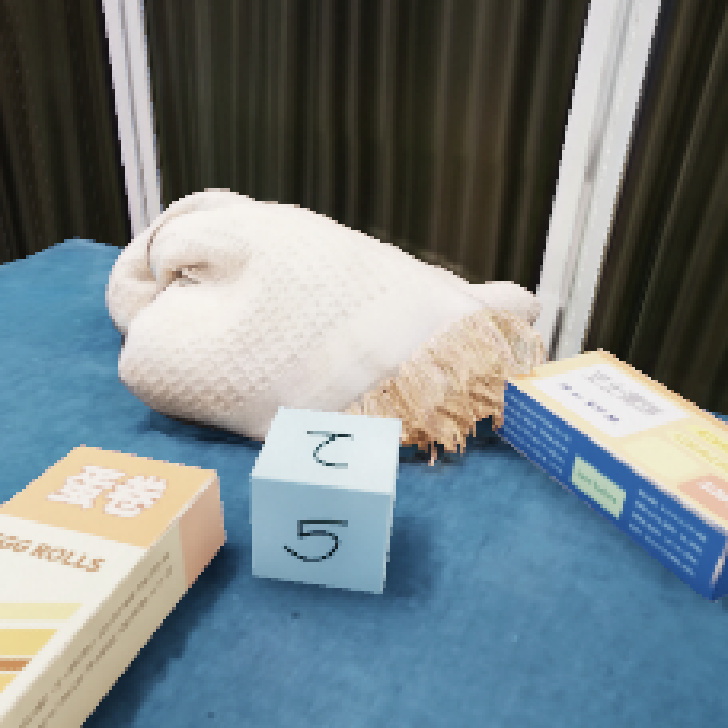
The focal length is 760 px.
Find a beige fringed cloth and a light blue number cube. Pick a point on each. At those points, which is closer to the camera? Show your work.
Beige fringed cloth: at (346, 333), depth ≈ 49.9 cm
Light blue number cube: at (304, 477), depth ≈ 38.1 cm
Compare the depths: 38.1 < 49.9
Closer: light blue number cube
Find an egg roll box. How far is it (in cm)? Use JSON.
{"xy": [39, 614], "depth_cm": 32.0}
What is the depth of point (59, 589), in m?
0.333
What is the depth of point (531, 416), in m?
0.515
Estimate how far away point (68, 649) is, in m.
0.311
